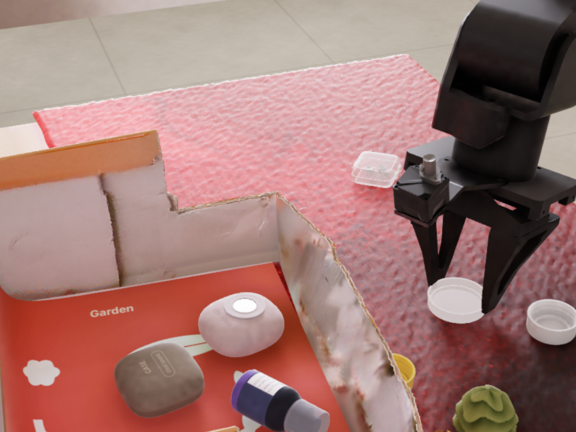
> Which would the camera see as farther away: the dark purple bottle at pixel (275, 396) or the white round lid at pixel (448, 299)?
white round lid
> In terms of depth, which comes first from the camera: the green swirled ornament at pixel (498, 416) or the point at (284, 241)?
green swirled ornament at pixel (498, 416)
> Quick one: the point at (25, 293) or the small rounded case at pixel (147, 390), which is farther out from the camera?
point at (25, 293)
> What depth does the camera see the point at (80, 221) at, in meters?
0.676
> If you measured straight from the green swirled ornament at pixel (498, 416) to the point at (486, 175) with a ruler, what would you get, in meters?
0.154
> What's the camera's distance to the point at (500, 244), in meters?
0.623
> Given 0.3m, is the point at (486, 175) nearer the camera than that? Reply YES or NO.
NO
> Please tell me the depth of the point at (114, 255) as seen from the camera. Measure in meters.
0.697
